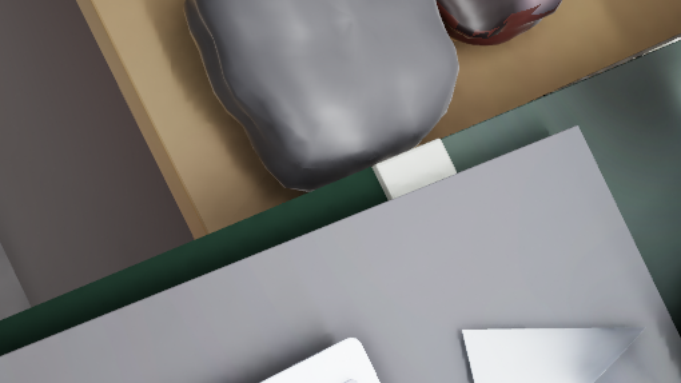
What's the distance to the spot at pixel (107, 376) from the camera position? Roughly is fine.
Answer: 43 centimetres
What's the distance to the silver-white folded sheet at (517, 374) from the camera position? Roughly is fine.
Answer: 50 centimetres
What's the distance to the spot at pixel (204, 363) from the camera position? Roughly is fine.
Answer: 45 centimetres
What's the distance to the spot at pixel (108, 35) from the camera position? Roughly is fine.
Answer: 58 centimetres
